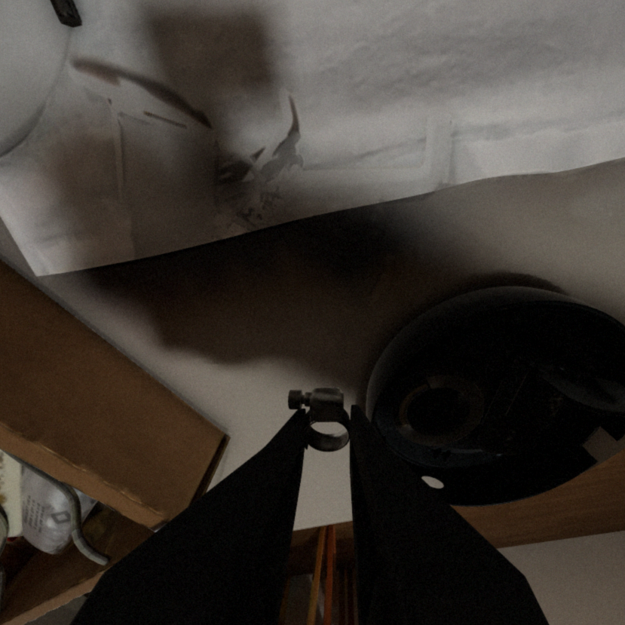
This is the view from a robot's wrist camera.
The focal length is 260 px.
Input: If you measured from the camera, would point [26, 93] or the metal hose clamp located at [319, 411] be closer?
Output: The metal hose clamp located at [319, 411]
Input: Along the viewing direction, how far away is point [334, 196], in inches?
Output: 5.2 inches
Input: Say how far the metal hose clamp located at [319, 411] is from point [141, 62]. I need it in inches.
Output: 6.1 inches
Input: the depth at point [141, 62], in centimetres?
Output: 12.5 centimetres
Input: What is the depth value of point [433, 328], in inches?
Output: 4.8 inches
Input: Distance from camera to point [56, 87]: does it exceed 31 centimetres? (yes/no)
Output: No
